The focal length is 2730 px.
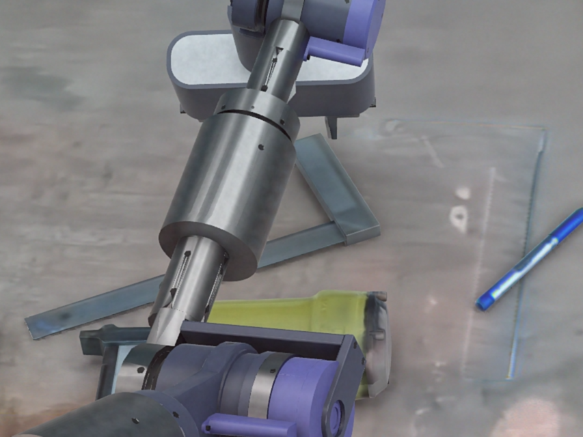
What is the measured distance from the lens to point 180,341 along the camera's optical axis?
1823 millimetres

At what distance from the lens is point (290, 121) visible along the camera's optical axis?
6.283 ft

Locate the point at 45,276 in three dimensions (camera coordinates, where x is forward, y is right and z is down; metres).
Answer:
(2.258, -0.203, 0.048)

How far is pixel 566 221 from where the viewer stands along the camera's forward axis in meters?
2.256

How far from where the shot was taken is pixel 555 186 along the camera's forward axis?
7.573ft

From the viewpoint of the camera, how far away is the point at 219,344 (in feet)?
5.844

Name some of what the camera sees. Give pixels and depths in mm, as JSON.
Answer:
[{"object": "grey try square", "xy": [350, 216], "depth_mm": 2274}]

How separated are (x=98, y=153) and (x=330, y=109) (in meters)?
0.279

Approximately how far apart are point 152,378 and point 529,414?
1.388ft

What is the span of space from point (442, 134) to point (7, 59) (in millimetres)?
412

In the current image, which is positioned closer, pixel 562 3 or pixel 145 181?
pixel 145 181

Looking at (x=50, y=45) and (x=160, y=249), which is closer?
(x=160, y=249)

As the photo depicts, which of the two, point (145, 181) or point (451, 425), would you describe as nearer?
point (451, 425)

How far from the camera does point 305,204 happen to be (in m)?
2.308

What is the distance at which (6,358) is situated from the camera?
7.177ft

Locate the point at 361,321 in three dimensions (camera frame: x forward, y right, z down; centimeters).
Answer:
(210.2, 5.4, 8.0)

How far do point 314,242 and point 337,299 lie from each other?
0.478ft

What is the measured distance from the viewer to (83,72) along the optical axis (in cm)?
246.2
